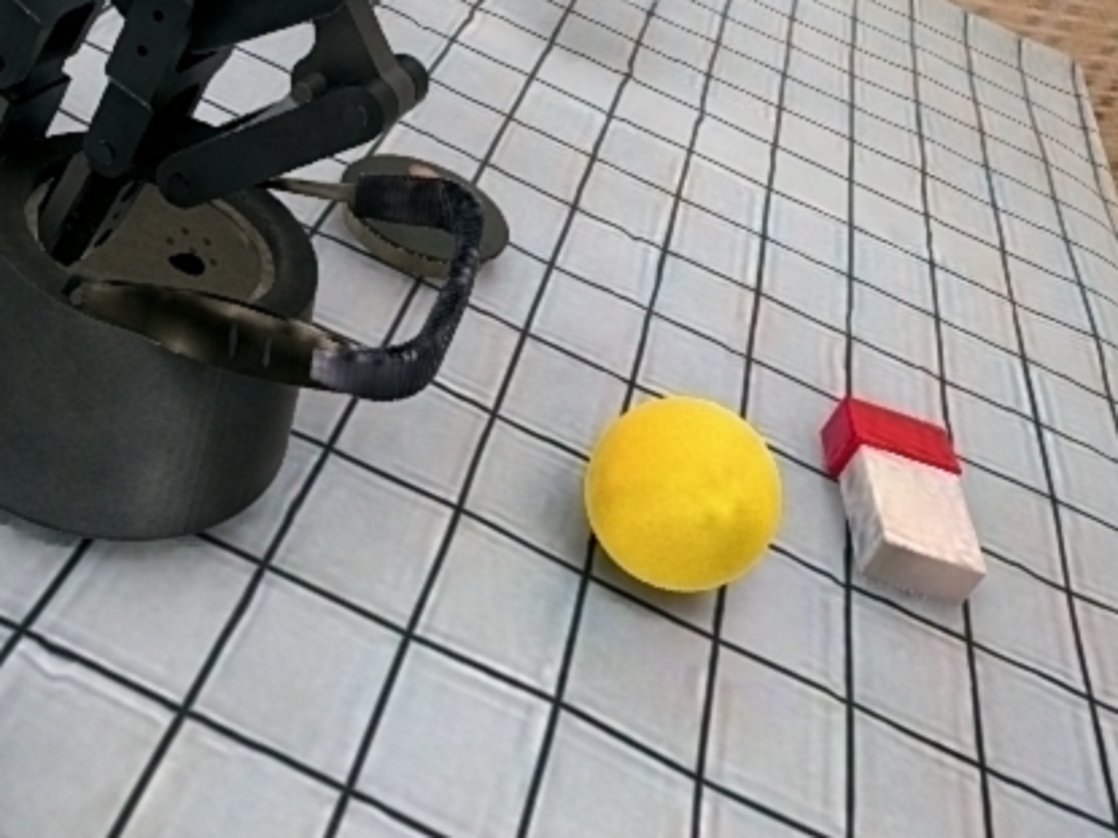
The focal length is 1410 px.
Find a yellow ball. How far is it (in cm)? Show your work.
Pixel: (661, 497)
Edges: (585, 493), (780, 493)
Size in the image = 780 − 585 = 195 px
Real size ≈ 5.0 cm
Distance from the camera = focal length × real size / size in the image = 1410 × 5.0 / 195 = 36.2 cm
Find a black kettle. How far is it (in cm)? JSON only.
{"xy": [119, 437], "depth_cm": 30.6}
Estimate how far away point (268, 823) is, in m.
0.282
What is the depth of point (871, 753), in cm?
35.8
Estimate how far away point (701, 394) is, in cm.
46.4
